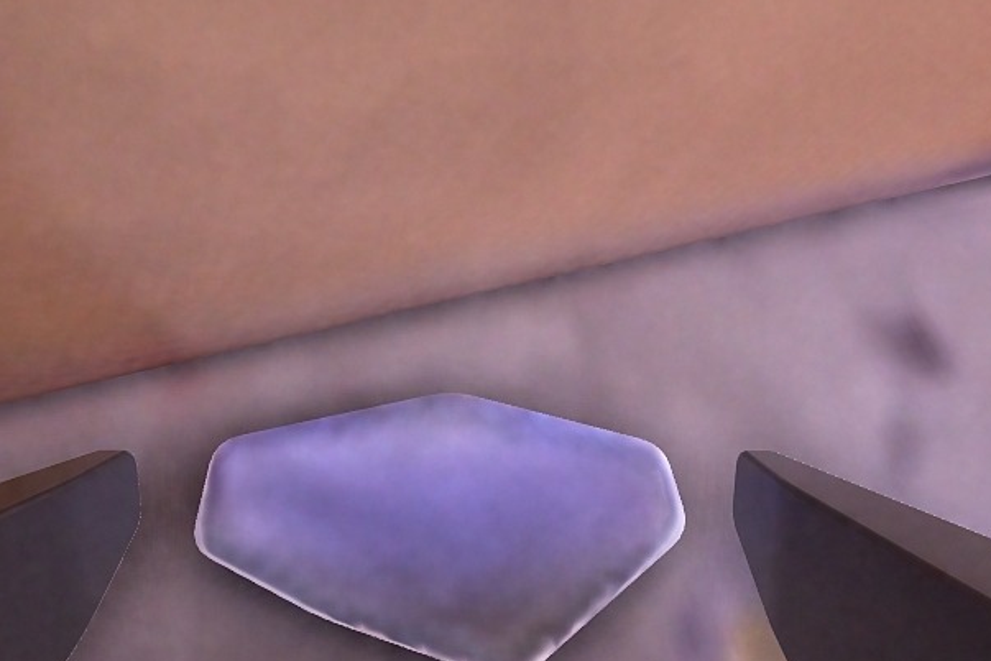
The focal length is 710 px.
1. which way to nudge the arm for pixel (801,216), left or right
right
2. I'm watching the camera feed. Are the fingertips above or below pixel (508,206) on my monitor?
below
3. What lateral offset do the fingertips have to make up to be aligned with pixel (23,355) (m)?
left by 0.060 m
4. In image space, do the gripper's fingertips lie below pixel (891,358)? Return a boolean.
true
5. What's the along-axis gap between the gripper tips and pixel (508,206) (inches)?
0.6 in
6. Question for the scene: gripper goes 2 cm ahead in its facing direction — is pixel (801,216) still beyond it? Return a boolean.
true
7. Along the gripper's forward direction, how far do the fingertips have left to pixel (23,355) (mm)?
11 mm
